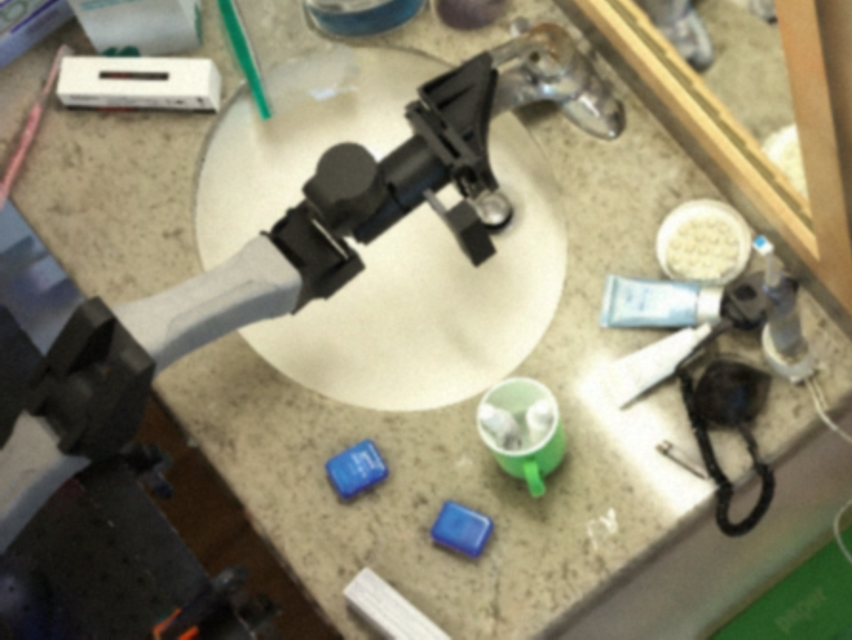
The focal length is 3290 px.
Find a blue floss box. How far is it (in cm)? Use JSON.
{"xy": [453, 528], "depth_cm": 309.1}
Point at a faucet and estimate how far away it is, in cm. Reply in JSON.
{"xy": [547, 46], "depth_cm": 316.3}
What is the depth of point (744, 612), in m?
3.501
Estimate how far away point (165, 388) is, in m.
3.200
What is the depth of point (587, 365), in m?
3.155
